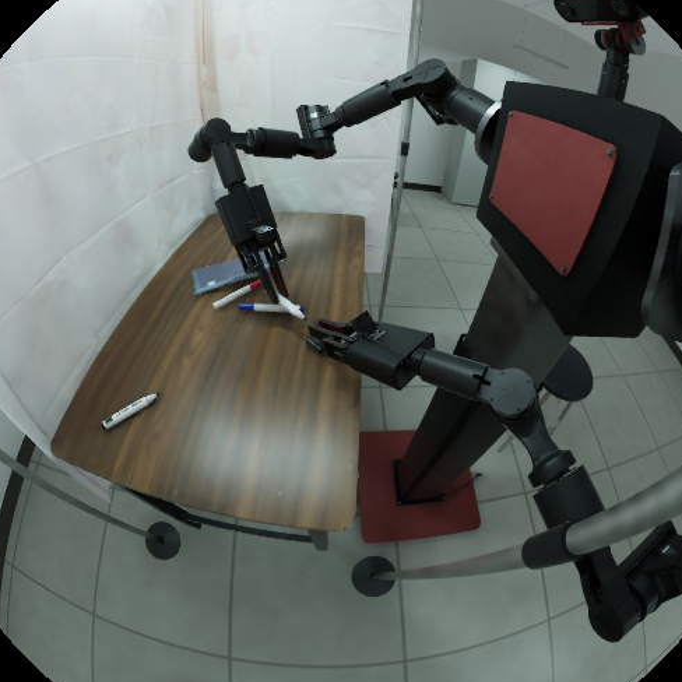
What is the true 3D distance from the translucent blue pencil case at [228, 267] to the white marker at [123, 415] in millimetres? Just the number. 476
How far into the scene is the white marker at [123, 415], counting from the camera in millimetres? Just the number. 455
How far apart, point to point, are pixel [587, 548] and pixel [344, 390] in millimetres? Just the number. 453
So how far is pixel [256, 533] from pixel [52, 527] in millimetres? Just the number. 1094
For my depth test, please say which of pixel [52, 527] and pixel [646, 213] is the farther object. pixel [52, 527]
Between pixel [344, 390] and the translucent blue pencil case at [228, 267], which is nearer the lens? pixel [344, 390]
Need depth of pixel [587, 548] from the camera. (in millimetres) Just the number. 108
